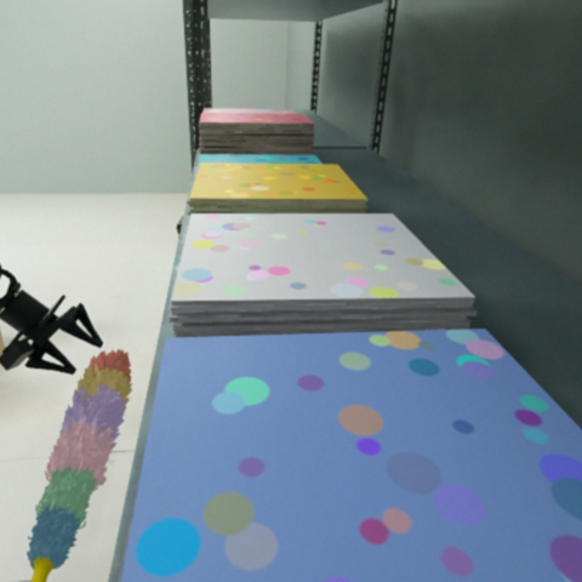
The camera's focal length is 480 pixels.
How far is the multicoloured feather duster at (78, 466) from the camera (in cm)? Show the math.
Actual span ≈ 8.1 cm
Edge pixels: (49, 457), (104, 474)
Apparent span = √((104 − 49)² + (474 − 457)²) = 58 px
Distance = focal length × actual span / apparent span = 480 × 8.1 / 58 = 67.0 cm
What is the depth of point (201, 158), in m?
1.15
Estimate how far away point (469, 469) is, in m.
0.29
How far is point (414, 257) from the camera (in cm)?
53.8
